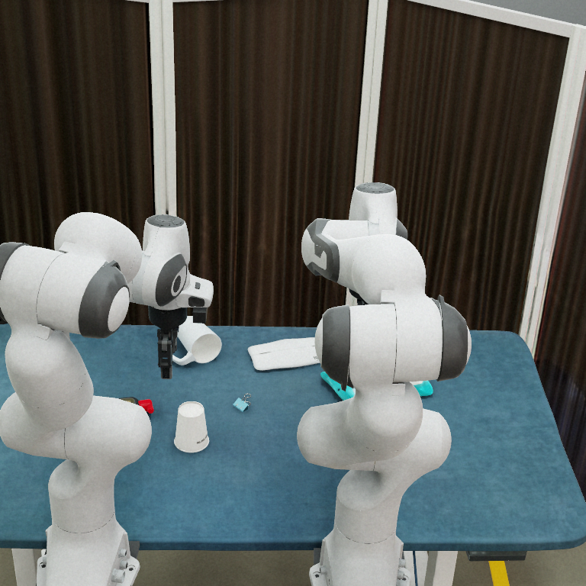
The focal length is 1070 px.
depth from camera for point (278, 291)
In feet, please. About 10 feet from the camera.
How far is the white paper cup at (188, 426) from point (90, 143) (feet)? Close to 3 feet.
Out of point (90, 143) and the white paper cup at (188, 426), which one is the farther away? I'd go with point (90, 143).
